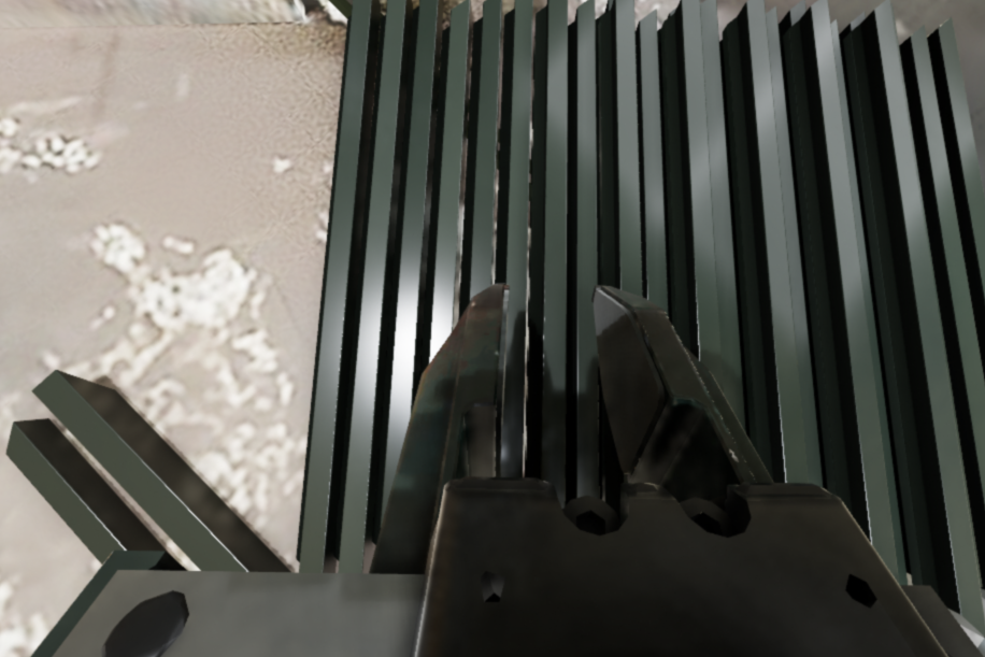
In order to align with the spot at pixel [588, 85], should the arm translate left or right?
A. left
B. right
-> B. right
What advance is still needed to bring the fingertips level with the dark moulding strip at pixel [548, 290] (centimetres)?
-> 1.4 centimetres
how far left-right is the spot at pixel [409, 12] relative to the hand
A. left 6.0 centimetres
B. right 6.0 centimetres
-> A. left 6.0 centimetres
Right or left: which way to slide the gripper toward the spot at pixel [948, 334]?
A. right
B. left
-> A. right
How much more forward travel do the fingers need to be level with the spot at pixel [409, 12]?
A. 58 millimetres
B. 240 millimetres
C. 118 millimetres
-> C. 118 millimetres
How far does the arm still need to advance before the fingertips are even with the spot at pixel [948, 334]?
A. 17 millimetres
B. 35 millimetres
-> A. 17 millimetres
